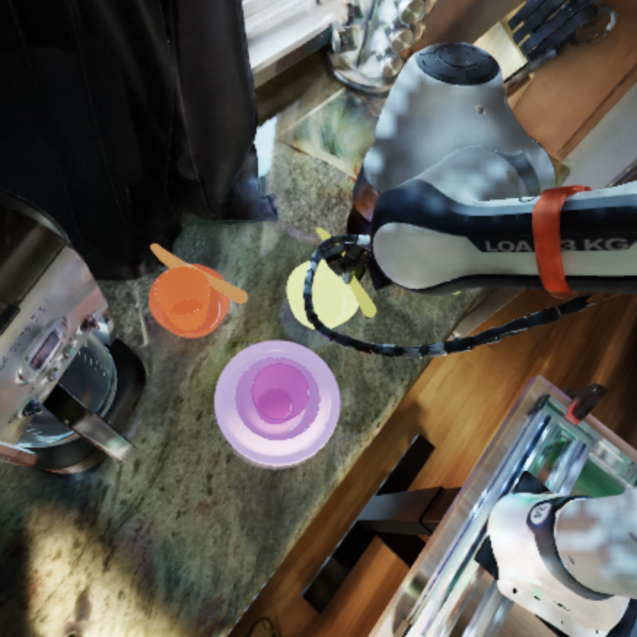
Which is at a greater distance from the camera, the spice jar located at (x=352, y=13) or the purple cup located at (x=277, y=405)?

spice jar

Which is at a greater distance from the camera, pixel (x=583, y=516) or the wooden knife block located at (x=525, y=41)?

wooden knife block located at (x=525, y=41)

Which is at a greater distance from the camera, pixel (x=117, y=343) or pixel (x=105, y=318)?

pixel (x=117, y=343)

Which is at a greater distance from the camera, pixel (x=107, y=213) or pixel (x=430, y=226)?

pixel (x=107, y=213)

